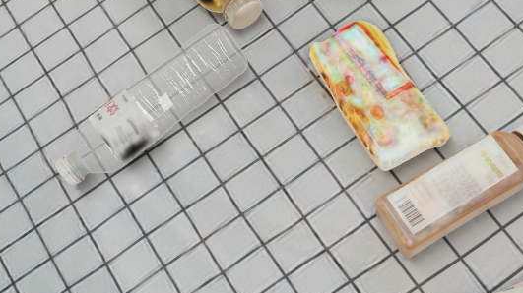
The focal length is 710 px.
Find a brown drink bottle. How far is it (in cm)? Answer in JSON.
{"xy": [489, 159], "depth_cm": 62.1}
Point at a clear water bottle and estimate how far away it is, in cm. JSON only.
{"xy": [140, 119], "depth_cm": 69.5}
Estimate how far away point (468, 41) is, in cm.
71.5
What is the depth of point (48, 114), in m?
0.78
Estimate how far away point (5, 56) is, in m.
0.82
